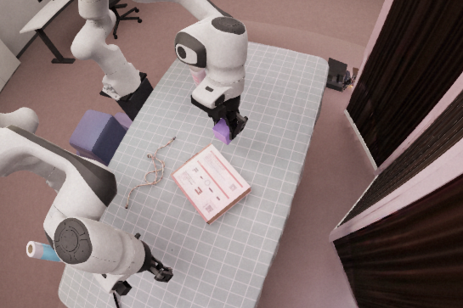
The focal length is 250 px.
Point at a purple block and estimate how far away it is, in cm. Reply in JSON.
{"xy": [223, 131], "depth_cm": 68.5}
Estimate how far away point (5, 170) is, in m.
0.29
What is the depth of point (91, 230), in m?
0.29
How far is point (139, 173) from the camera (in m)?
0.84
